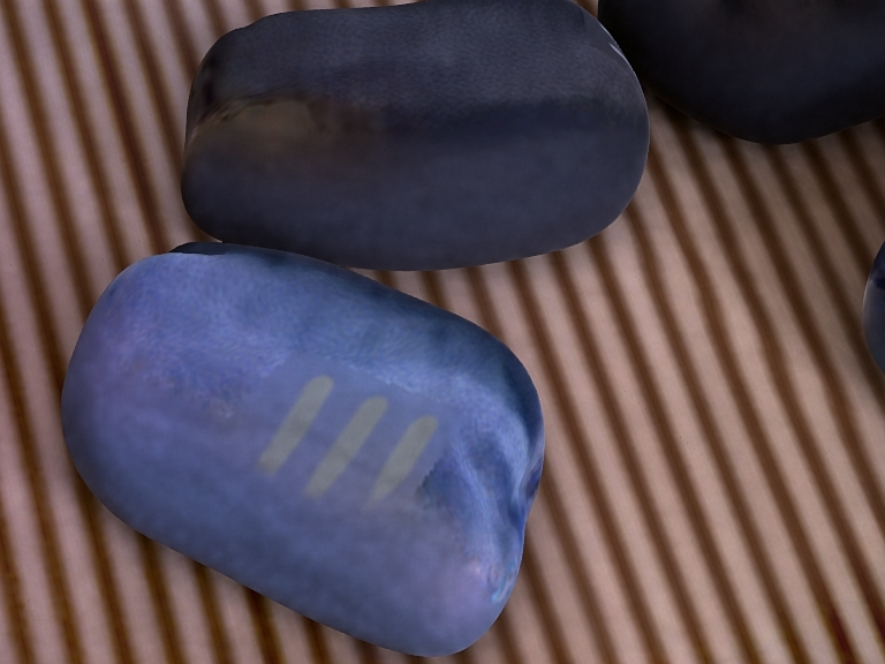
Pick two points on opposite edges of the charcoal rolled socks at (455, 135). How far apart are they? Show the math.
Physical size ≈ 8.7 cm
Endpoints: (185, 135), (649, 135)
Apparent size = 649 − 185 = 464 px
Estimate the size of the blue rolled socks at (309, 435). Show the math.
Physical size ≈ 8.4 cm
Endpoints: (78, 340), (525, 525)
Apparent size = √((525 − 78)² + (525 − 340)²) = 484 px
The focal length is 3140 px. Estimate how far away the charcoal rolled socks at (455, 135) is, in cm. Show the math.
Depth = focal length × physical size / apparent size = 3140 × 8.7 / 464 = 58.9 cm
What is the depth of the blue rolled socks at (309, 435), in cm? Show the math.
Depth = focal length × physical size / apparent size = 3140 × 8.4 / 484 = 54.5 cm
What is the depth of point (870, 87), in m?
0.611
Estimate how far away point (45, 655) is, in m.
0.542
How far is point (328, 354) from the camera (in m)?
0.531
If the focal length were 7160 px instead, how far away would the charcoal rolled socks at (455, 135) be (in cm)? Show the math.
Depth = focal length × physical size / apparent size = 7160 × 8.7 / 464 = 134.2 cm
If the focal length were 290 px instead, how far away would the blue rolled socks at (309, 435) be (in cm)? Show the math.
Depth = focal length × physical size / apparent size = 290 × 8.4 / 484 = 5.0 cm
